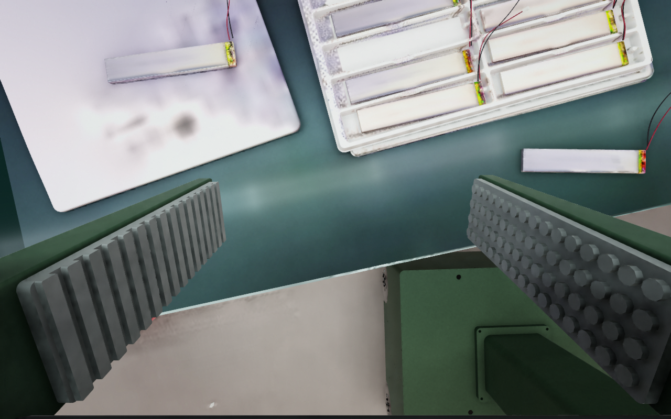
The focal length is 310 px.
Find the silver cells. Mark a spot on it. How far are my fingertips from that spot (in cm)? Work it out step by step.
Where the fingertips would meet: at (343, 199), depth ≈ 12.2 cm
Silver cells: at (604, 55), depth ≈ 30.2 cm
Forward = object depth − fingertip depth = 30.2 − 12.2 = 18.0 cm
Right of the fingertips ≈ 26.2 cm
Down from the fingertips ≈ -14.7 cm
Straight-line distance = √(forward² + right² + down²) = √(18.0² + 26.2² + (-14.7)²) = 35.0 cm
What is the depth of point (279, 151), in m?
0.32
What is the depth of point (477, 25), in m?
0.30
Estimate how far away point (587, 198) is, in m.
0.32
